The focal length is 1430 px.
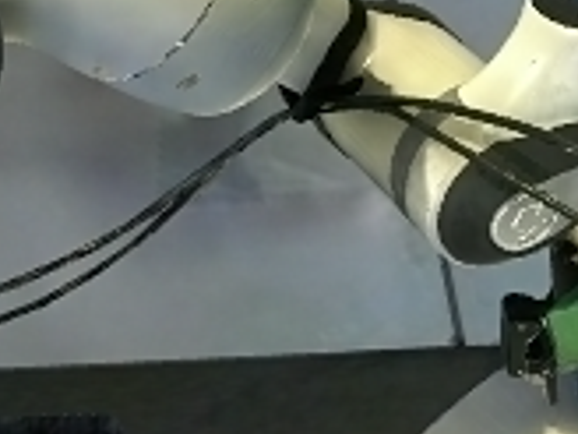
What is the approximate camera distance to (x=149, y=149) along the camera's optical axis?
6.009 ft

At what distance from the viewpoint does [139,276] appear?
6.625 feet

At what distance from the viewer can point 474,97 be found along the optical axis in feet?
2.54

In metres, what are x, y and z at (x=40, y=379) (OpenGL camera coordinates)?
(-0.382, -0.250, -2.201)

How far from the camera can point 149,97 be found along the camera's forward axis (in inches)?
24.83

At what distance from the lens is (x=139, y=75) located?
0.61 meters

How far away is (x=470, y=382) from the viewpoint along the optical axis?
2013mm

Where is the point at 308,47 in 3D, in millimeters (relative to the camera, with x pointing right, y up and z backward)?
(11, 94, -794)

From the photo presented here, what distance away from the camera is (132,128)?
180.8 centimetres

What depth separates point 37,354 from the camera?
7.162ft

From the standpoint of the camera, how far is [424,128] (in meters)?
0.76
